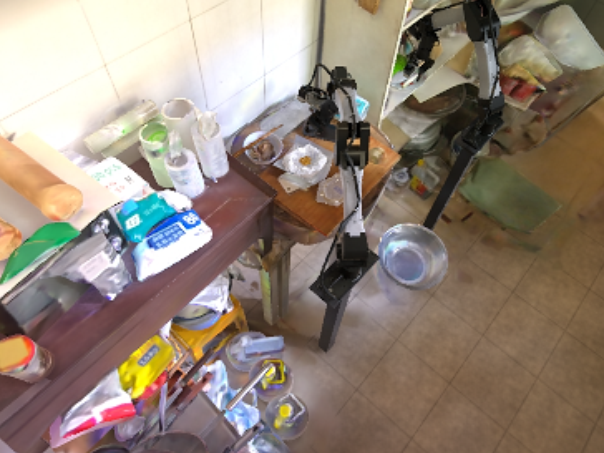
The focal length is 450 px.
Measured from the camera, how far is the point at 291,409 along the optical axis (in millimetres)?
1650

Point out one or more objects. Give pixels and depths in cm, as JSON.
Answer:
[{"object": "steel basin", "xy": [418, 259], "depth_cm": 217.3}, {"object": "jar", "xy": [24, 349], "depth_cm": 90.2}]

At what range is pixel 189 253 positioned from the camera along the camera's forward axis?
1107mm

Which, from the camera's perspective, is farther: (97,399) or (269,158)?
(269,158)

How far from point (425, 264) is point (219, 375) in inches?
44.27

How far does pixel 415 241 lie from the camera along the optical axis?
7.161ft

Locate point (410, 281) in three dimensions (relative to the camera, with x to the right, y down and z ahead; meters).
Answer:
(0.520, 0.261, 2.112)

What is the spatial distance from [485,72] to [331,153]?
1.961 feet

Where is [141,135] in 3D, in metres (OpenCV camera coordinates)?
(-0.376, -0.216, 1.100)

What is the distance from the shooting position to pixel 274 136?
61.39 inches

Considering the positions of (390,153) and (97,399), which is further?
(390,153)

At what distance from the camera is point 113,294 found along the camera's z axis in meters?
1.047

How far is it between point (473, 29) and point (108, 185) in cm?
120.5

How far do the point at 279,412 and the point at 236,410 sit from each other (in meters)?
0.208

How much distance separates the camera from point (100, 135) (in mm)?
1170

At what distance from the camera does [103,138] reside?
117.3 cm

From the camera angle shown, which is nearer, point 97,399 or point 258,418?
point 97,399

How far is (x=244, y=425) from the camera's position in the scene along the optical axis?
1533 mm
